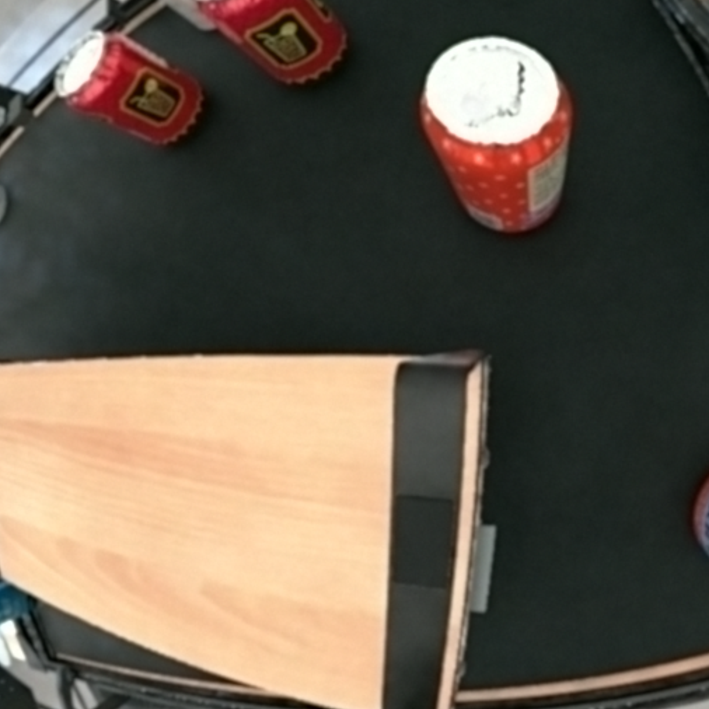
* **the spot at (699, 313) observed depth:** 245 mm
* **the red cola can located at (276, 7) z-depth:** 241 mm
* **the red fruit soda can located at (499, 143) distance to camera:** 172 mm
* **the wooden shelf located at (356, 485) observed depth:** 210 mm
* **the spot at (289, 171) depth:** 343 mm
* **camera depth of the spot at (243, 670):** 235 mm
